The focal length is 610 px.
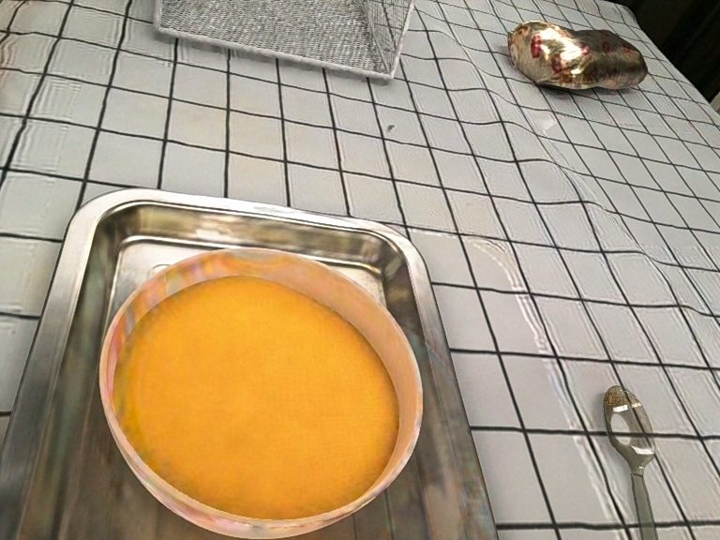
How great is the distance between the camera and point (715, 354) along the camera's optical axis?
0.394 metres

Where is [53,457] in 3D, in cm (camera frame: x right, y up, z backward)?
(-11.2, -6.9, -22.2)

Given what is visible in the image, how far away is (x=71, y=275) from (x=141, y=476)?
0.390 ft

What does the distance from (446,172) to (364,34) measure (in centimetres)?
19.4

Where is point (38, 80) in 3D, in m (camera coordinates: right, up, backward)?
(-0.201, 0.119, -0.378)

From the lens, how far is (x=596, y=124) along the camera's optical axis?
58.3cm

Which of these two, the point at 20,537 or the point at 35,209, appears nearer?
the point at 20,537

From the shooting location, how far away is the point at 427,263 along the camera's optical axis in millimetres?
373

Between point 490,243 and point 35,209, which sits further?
point 490,243

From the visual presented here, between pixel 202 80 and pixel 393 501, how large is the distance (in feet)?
1.044

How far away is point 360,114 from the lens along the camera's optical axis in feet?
1.527

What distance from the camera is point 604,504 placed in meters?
0.293

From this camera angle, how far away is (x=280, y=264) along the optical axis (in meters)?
0.263

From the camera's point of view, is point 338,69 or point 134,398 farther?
point 338,69

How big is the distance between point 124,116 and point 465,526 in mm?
307

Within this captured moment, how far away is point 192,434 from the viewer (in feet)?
0.694

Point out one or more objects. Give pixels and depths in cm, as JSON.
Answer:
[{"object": "wire mesh holder", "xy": [206, 39], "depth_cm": 45.3}, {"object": "grey spoon", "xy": [626, 403], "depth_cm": 33.8}]

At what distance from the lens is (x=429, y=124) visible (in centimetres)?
48.9
